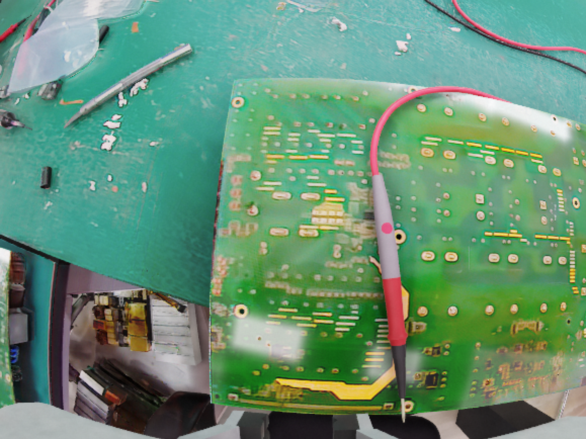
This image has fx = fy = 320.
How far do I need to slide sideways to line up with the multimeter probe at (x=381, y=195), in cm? Right: 3.9cm.
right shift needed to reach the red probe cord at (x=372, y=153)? Yes.
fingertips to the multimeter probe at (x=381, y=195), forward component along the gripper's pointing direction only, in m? About 0.031m.
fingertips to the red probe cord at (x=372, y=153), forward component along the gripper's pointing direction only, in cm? About 3.4cm.
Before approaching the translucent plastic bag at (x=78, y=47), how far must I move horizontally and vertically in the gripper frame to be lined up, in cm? Left: 23.5cm, up: 28.1cm.
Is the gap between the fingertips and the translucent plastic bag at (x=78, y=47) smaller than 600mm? Yes.
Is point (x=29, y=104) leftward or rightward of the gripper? Left.
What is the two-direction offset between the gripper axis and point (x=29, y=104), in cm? Left: 31.6cm, up: 24.0cm.
